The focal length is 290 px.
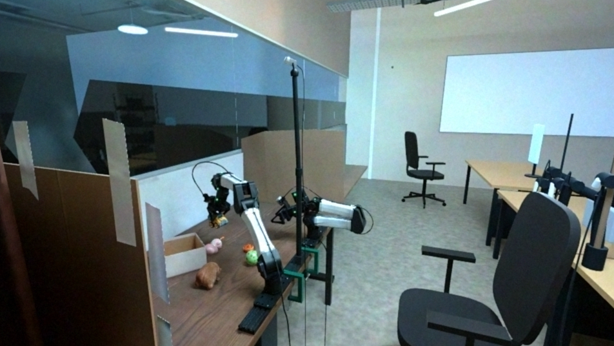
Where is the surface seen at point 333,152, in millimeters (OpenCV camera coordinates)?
(181, -143, 2026)

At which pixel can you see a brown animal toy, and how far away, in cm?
(211, 268), 118.4 cm

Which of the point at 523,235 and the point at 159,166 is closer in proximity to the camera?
the point at 523,235

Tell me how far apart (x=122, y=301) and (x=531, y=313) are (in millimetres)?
1317

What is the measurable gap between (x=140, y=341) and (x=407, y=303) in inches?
51.64

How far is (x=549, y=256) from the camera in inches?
41.62

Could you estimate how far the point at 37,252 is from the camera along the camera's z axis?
62.7cm

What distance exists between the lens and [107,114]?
1.26m

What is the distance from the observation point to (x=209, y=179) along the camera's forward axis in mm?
1892

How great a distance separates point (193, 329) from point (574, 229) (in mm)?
1306

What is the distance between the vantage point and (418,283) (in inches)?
98.41

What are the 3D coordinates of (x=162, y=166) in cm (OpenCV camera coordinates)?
(-79.6, -3.8, 157.8)

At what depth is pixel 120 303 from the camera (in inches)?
22.16

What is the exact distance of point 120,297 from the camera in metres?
0.56

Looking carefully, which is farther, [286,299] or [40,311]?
[286,299]

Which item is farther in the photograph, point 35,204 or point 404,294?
point 404,294

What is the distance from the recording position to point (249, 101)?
239.2 cm

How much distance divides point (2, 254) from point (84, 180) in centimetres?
27.7
